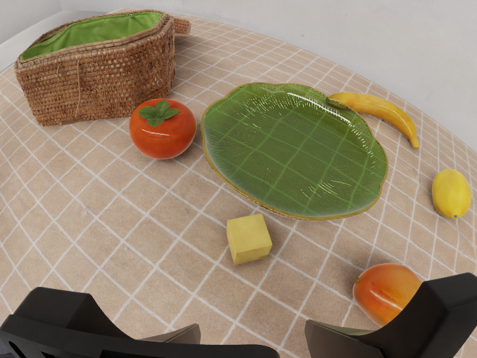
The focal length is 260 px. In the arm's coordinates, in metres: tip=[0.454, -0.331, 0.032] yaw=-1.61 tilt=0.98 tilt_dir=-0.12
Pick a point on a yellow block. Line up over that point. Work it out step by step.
Yellow block: pixel (244, 233)
Where the gripper would land: (241, 335)
Offset right in the image ~ 0.003 m
Offset up in the image ~ 0.089 m
Image right, in the arm's axes = (cos(yaw), sin(yaw)) = (cos(-1.61), sin(-1.61)) = (-0.039, -0.999)
Image up, in the arm's axes = (-sin(yaw), cos(yaw)) = (0.999, -0.039)
Move = offset right * image right + offset up * image up = 0.003 * (-0.039, -0.999) + 0.089 * (0.999, -0.039) = (0.089, -0.006) m
New position = tip + move = (0.454, -0.331) + (0.089, -0.006) = (0.543, -0.337) m
Distance to move = sqrt(0.089**2 + (-0.006)**2) = 0.089 m
Lined up to begin with (within 0.02 m)? 0.089 >= 0.02, so no
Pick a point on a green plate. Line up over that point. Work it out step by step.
Green plate: pixel (285, 139)
Where the gripper would land: (241, 335)
Offset right in the image ~ 0.066 m
Offset up in the image ~ 0.249 m
Image right, in the arm's axes = (cos(yaw), sin(yaw)) = (cos(-1.61), sin(-1.61)) = (-0.039, -0.999)
Image up, in the arm's axes = (-sin(yaw), cos(yaw)) = (0.999, -0.039)
Move = offset right * image right + offset up * image up = 0.066 * (-0.039, -0.999) + 0.249 * (0.999, -0.039) = (0.246, -0.076) m
New position = tip + move = (0.454, -0.331) + (0.246, -0.076) = (0.700, -0.407) m
Distance to move = sqrt(0.246**2 + (-0.076)**2) = 0.257 m
Lined up to begin with (within 0.02 m)? 0.257 >= 0.02, so no
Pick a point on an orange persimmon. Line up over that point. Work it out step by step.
Orange persimmon: pixel (170, 117)
Where the gripper would land: (241, 335)
Offset right in the image ~ -0.083 m
Offset up in the image ~ 0.218 m
Image right, in the arm's axes = (cos(yaw), sin(yaw)) = (cos(-1.61), sin(-1.61)) = (-0.039, -0.999)
Image up, in the arm's axes = (-sin(yaw), cos(yaw)) = (0.999, -0.039)
Move = offset right * image right + offset up * image up = -0.083 * (-0.039, -0.999) + 0.218 * (0.999, -0.039) = (0.221, 0.074) m
New position = tip + move = (0.454, -0.331) + (0.221, 0.074) = (0.675, -0.257) m
Distance to move = sqrt(0.221**2 + 0.074**2) = 0.233 m
Lined up to begin with (within 0.02 m)? 0.233 >= 0.02, so no
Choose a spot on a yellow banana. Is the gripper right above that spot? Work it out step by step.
Yellow banana: pixel (379, 110)
Where the gripper would land: (241, 335)
Offset right in the image ~ 0.257 m
Offset up in the image ~ 0.345 m
Image right, in the arm's axes = (cos(yaw), sin(yaw)) = (cos(-1.61), sin(-1.61)) = (-0.039, -0.999)
Image up, in the arm's axes = (-sin(yaw), cos(yaw)) = (0.999, -0.039)
Move = offset right * image right + offset up * image up = 0.257 * (-0.039, -0.999) + 0.345 * (0.999, -0.039) = (0.335, -0.270) m
New position = tip + move = (0.454, -0.331) + (0.335, -0.270) = (0.789, -0.601) m
Distance to move = sqrt(0.335**2 + (-0.270)**2) = 0.430 m
Lined up (within 0.02 m)? 0.430 >= 0.02, so no
